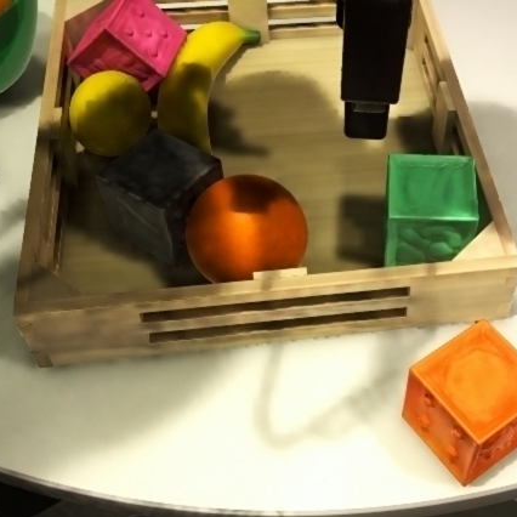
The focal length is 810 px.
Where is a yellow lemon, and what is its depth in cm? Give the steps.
Position in the image: (112, 124)
Edge pixels: (75, 138), (142, 86)
Span in the image = sqrt((142 - 75)^2 + (138 - 86)^2) = 85 px
Actual span ≈ 5.7 cm
Distance from the camera = focal length * actual span / span in the image = 810 * 5.7 / 85 = 54.3 cm
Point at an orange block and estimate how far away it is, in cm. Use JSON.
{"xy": [473, 386], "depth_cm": 41.7}
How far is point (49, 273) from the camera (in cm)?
45.0
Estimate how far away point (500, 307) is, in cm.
49.6
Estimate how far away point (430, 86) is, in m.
0.624
